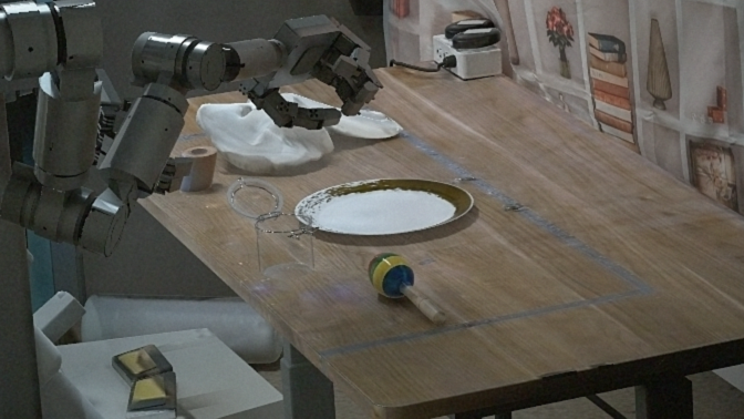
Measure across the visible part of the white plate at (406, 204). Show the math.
Real span ≈ 26.1 cm
Edges: (295, 206), (471, 206)
Span in pixels = 471 − 295 = 176 px
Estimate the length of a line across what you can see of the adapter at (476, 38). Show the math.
Real span ≈ 8.5 cm
Edges: (451, 43), (500, 35)
Span in pixels = √((500 − 451)² + (43 − 35)²) = 50 px
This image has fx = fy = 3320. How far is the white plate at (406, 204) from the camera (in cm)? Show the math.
Depth = focal length × real span / span in pixels = 3320 × 26.1 / 176 = 492.3 cm
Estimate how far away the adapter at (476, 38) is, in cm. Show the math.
Depth = focal length × real span / span in pixels = 3320 × 8.5 / 50 = 564.4 cm
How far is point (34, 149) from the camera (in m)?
4.126
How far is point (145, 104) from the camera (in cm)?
423.8
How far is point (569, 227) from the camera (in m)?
4.784
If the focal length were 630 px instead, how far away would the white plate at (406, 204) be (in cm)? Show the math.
Depth = focal length × real span / span in pixels = 630 × 26.1 / 176 = 93.4 cm
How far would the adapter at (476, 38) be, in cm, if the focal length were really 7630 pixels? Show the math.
Depth = focal length × real span / span in pixels = 7630 × 8.5 / 50 = 1297.1 cm
